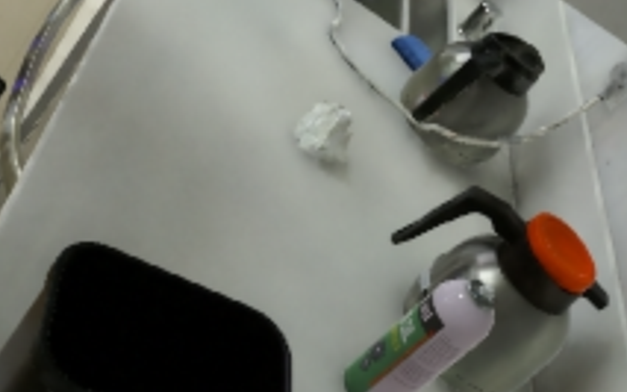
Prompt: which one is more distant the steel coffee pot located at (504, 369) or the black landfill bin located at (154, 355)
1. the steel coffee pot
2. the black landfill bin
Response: 1

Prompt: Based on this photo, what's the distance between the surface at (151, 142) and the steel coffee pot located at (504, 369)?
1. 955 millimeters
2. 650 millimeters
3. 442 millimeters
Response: 3

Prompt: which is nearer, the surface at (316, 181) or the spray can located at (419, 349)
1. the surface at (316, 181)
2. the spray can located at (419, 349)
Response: 2

